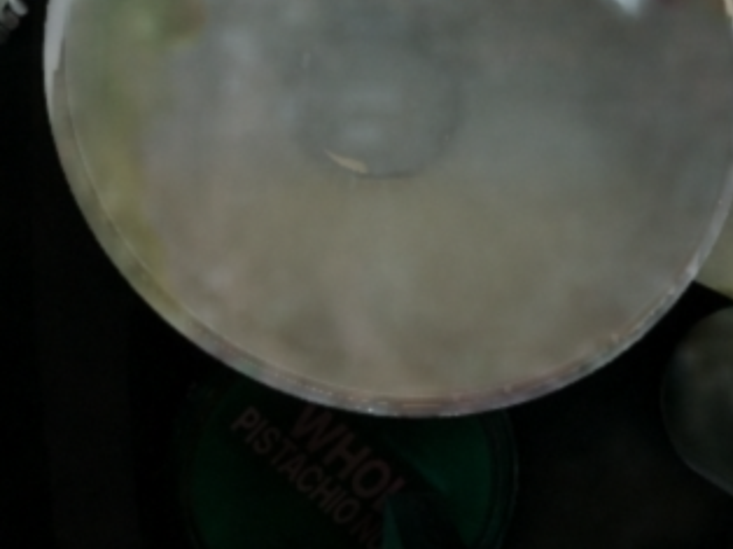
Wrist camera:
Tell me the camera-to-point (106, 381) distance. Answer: roughly 17.4 cm
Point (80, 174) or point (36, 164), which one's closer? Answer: point (80, 174)
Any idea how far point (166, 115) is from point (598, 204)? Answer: roughly 8.6 cm
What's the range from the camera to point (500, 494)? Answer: roughly 18.1 cm
